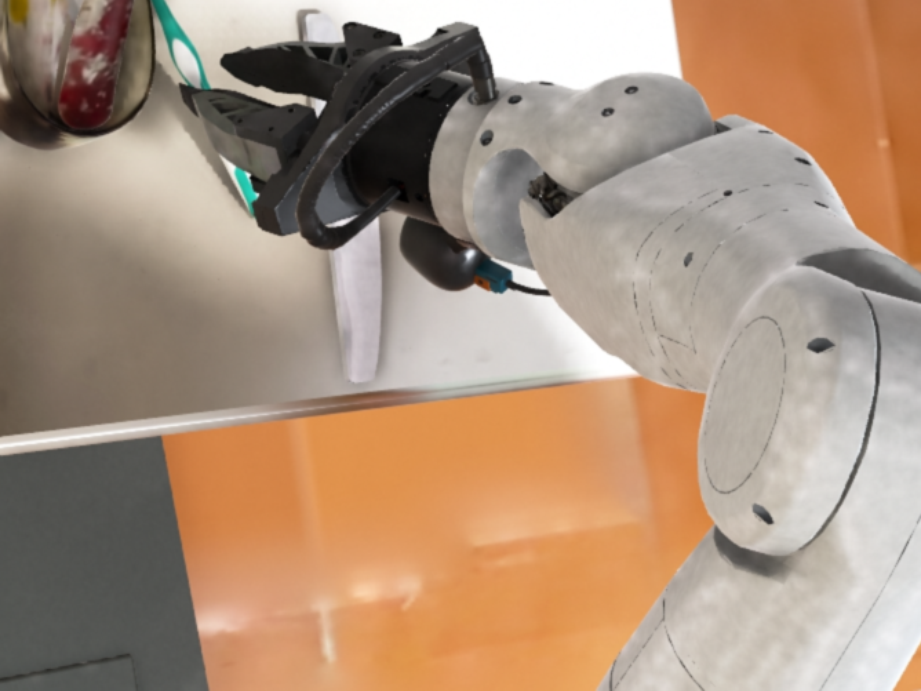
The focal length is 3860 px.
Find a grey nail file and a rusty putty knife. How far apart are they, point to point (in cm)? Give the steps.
Grey nail file: pixel (363, 313), depth ≈ 190.1 cm
Rusty putty knife: pixel (98, 18), depth ≈ 175.0 cm
Offset in the image plane ≈ 17.6 cm
Depth offset = 190.1 - 175.0 = 15.1 cm
Total distance = sqrt(offset in the image plane^2 + depth offset^2) = sqrt(17.6^2 + 15.1^2) = 23.2 cm
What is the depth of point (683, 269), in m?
1.493
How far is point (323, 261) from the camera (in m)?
1.896
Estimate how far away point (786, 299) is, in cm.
135.6
